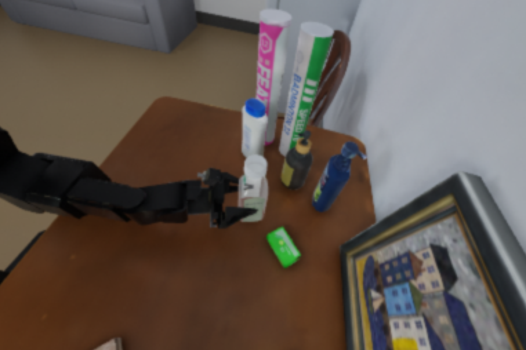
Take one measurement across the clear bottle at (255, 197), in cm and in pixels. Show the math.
True size ≈ 5.9 cm
Opposite edges: (239, 197), (267, 197)
Size in pixels = 267 − 239 = 28 px
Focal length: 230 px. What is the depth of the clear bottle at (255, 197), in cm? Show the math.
Depth = focal length × true size / size in pixels = 230 × 5.9 / 28 = 48.5 cm
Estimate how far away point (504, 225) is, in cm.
27.0
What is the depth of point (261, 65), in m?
0.560
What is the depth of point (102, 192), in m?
0.441
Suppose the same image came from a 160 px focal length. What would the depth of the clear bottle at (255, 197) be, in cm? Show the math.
Depth = focal length × true size / size in pixels = 160 × 5.9 / 28 = 33.7 cm
